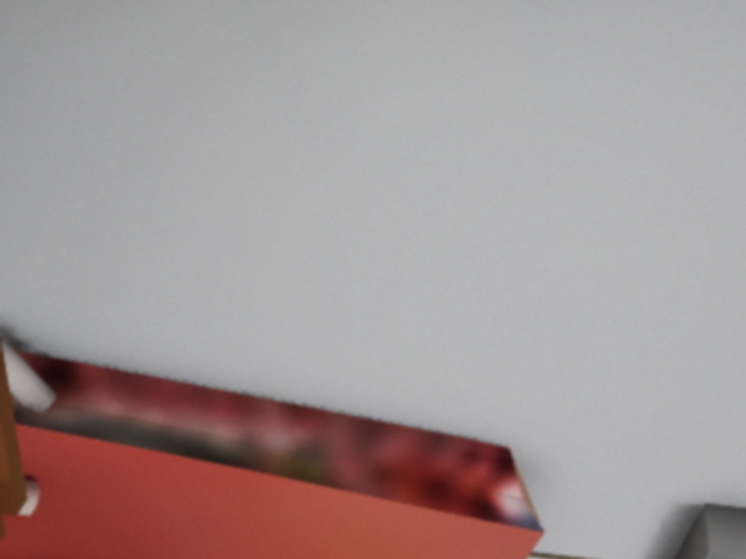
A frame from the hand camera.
(1) How should I move — left/right, up/down — so the gripper aims at the point at (x=132, y=544)?
Solution: 6.7 cm to the left / 9.7 cm down
(2) is it lined up with the point at (x=151, y=451) within 4 cm or not
Solution: no
